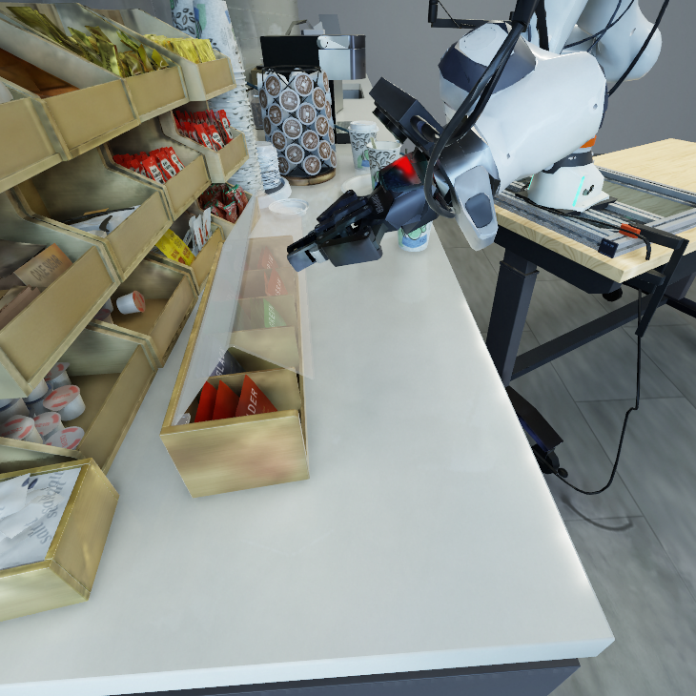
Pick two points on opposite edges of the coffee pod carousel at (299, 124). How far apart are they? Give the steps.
True span: about 17.1 cm
Edges: (264, 128), (328, 121)
Span in the image = sqrt((328 - 264)^2 + (128 - 121)^2) = 64 px
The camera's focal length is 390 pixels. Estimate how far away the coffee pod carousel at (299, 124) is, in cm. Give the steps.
Depth = focal length * true span / span in the image = 390 * 17.1 / 64 = 104.2 cm
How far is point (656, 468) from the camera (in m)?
1.34
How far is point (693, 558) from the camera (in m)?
1.12
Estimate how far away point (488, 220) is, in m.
0.38
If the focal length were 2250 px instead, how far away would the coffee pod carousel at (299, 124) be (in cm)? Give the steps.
Depth = focal length * true span / span in the image = 2250 * 17.1 / 64 = 601.2 cm
